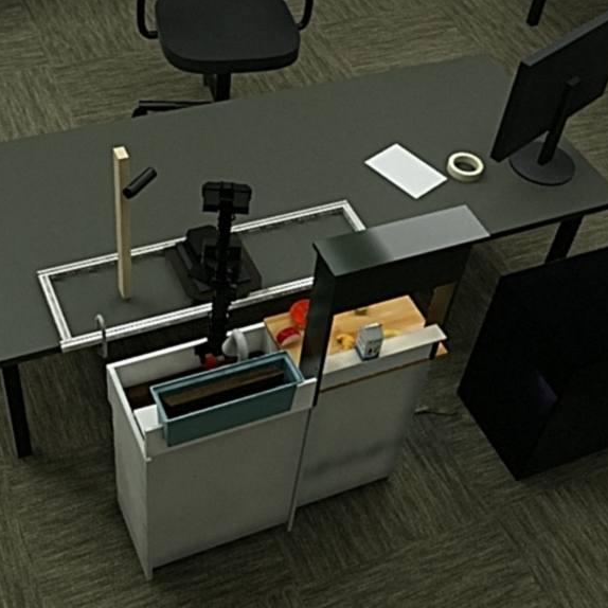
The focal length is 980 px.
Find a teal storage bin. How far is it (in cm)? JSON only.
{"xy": [217, 413], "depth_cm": 200.7}
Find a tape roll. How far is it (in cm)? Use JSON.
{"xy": [456, 173], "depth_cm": 283.6}
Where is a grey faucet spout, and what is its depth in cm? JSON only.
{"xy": [239, 347], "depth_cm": 204.6}
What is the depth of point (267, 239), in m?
2.60
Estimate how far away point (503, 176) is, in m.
2.88
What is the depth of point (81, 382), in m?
2.87
